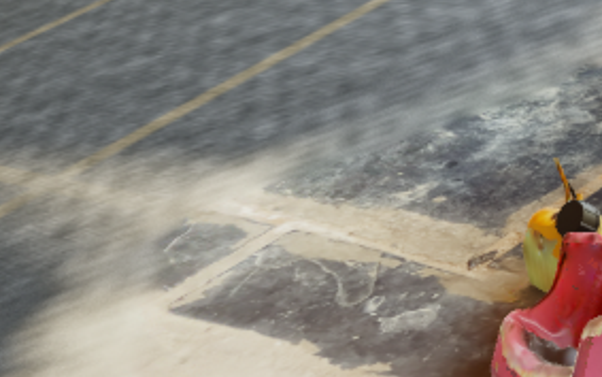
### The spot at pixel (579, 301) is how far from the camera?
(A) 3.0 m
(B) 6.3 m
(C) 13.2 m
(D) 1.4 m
D

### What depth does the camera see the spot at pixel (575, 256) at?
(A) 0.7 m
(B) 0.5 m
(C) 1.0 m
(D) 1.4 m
D

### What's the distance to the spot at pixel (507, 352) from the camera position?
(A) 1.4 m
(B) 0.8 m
A

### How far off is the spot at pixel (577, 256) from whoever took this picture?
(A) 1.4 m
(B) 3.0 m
A

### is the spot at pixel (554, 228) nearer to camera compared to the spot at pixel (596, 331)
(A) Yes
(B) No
B

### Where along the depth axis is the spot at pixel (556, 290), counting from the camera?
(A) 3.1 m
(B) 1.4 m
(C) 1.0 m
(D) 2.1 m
B

